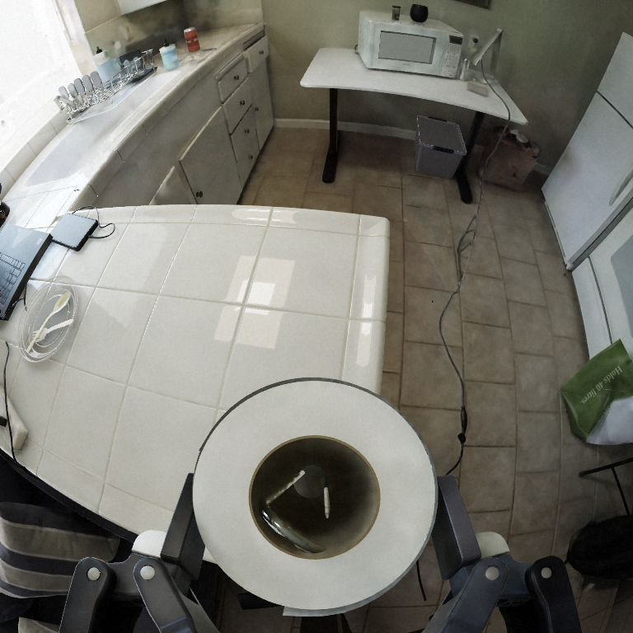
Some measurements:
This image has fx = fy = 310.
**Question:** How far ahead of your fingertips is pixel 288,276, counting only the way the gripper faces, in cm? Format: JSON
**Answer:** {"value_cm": 37.0}

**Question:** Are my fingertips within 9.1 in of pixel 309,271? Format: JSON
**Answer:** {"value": false}

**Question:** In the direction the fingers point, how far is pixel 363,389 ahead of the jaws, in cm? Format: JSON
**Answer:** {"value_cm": 0.9}

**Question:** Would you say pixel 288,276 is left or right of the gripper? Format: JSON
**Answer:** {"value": "left"}

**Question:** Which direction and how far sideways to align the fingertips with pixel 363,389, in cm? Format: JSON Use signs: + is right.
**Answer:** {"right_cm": 1.5}

